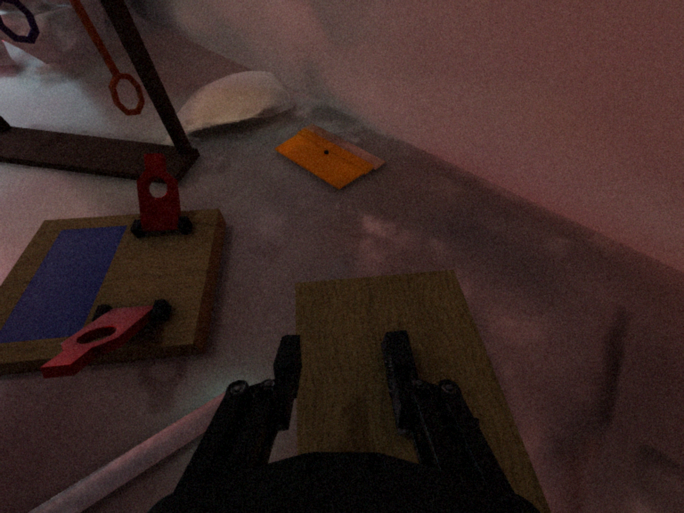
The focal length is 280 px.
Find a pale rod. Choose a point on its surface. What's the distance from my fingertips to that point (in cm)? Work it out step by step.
Where the fingertips would meet: at (343, 357), depth ≈ 12.5 cm
Pale rod: at (75, 502), depth ≈ 23.2 cm
Forward = object depth − fingertip depth = 23.2 − 12.5 = 10.7 cm
Right of the fingertips ≈ -21.9 cm
Down from the fingertips ≈ 15.8 cm
Distance = √(forward² + right² + down²) = √(10.7² + (-21.9)² + 15.8²) = 29.0 cm
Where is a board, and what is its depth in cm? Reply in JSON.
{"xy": [94, 273], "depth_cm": 34.3}
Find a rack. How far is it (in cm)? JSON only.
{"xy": [20, 141], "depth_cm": 53.1}
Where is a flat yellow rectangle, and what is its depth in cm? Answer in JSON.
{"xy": [334, 154], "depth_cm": 54.1}
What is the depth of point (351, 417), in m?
0.18
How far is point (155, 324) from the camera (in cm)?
30.7
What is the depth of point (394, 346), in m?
0.12
